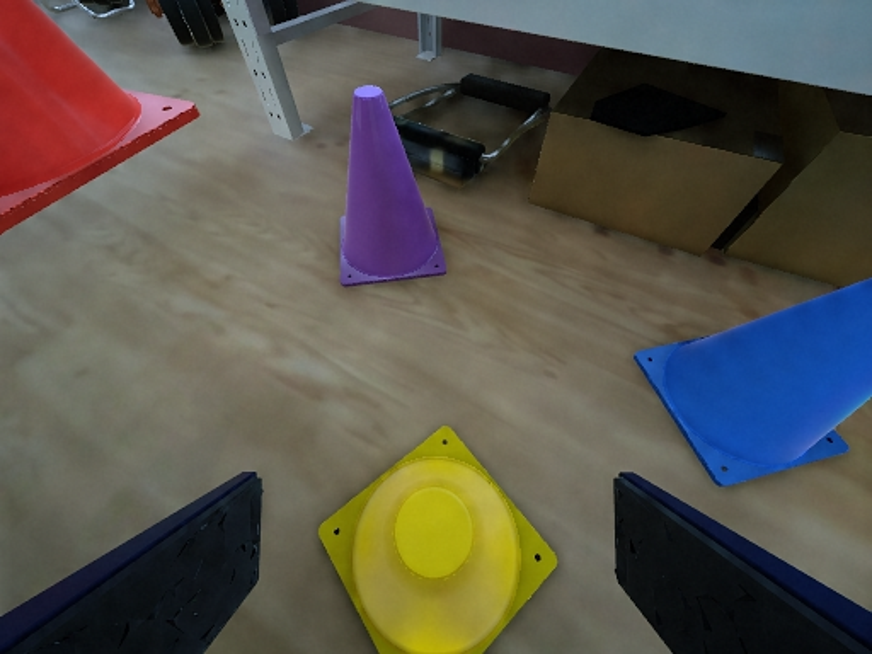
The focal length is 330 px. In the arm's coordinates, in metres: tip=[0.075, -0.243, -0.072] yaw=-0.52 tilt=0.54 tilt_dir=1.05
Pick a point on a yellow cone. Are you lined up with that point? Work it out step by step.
Yellow cone: pixel (447, 518)
Going straight down, the gripper lands at: (437, 533)
Gap right in the image ≈ 0.003 m
Gap up in the image ≈ 0.004 m
Image right, in the arm's axes = (cos(yaw), sin(yaw)) = (cos(-0.52), sin(-0.52)) = (0.868, -0.497)
Image up, in the arm's axes = (-sin(yaw), cos(yaw)) = (0.497, 0.868)
Move = gap right * image right + gap up * image up = 0.003 * (0.868, -0.497) + 0.004 * (0.497, 0.868) = (0.005, 0.002) m
Target = tip + move = (0.075, -0.243) + (0.005, 0.002) = (0.080, -0.241) m
Distance to move = sqrt(0.005^2 + 0.002^2) = 0.005 m
Lined up (within 0.02 m)? 0.005 < 0.02, so yes
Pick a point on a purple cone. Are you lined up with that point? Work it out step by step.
Purple cone: pixel (378, 159)
Going straight down, the gripper lands at: (437, 533)
Gap right in the image ≈ -0.054 m
Gap up in the image ≈ 0.303 m
Image right, in the arm's axes = (cos(yaw), sin(yaw)) = (cos(-0.52), sin(-0.52)) = (0.868, -0.497)
Image up, in the arm's axes = (-sin(yaw), cos(yaw)) = (0.497, 0.868)
Move = gap right * image right + gap up * image up = -0.054 * (0.868, -0.497) + 0.303 * (0.497, 0.868) = (0.104, 0.290) m
Target = tip + move = (0.075, -0.243) + (0.104, 0.290) = (0.179, 0.047) m
Distance to move = sqrt(0.104^2 + 0.290^2) = 0.308 m
Lined up (within 0.02 m)? 0.308 >= 0.02, so no
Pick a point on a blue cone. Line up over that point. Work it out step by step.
Blue cone: pixel (772, 402)
Going straight down, the gripper lands at: (437, 533)
Gap right in the image ≈ 0.245 m
Gap up in the image ≈ 0.086 m
Image right, in the arm's axes = (cos(yaw), sin(yaw)) = (cos(-0.52), sin(-0.52)) = (0.868, -0.497)
Image up, in the arm's axes = (-sin(yaw), cos(yaw)) = (0.497, 0.868)
Move = gap right * image right + gap up * image up = 0.245 * (0.868, -0.497) + 0.086 * (0.497, 0.868) = (0.255, -0.047) m
Target = tip + move = (0.075, -0.243) + (0.255, -0.047) = (0.330, -0.290) m
Distance to move = sqrt(0.255^2 + (-0.047)^2) = 0.259 m
Lined up to begin with (within 0.02 m)? 0.259 >= 0.02, so no
